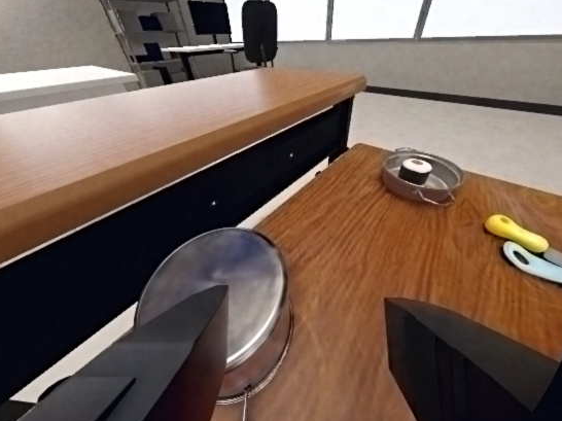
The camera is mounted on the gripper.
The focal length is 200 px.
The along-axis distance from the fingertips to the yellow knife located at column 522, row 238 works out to 136 mm.
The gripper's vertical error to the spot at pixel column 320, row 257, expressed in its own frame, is 17 mm down.
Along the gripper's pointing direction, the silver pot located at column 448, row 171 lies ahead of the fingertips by 214 mm.
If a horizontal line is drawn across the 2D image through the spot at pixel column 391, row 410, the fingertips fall above it.
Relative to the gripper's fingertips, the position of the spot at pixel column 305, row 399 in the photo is lower.
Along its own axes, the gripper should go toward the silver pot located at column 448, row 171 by 226 mm to the right and 88 mm up.
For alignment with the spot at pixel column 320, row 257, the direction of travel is right.
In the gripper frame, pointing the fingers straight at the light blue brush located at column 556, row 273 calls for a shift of 240 mm to the right and 23 mm down.
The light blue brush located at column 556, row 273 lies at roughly 181 mm from the camera.
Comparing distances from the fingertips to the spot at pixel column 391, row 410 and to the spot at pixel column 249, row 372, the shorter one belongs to the spot at pixel column 249, row 372.
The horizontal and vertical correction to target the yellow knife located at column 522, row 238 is 235 mm to the right and 5 mm up.
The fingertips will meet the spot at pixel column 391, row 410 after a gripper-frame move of 58 mm to the right, 88 mm down and 63 mm forward.
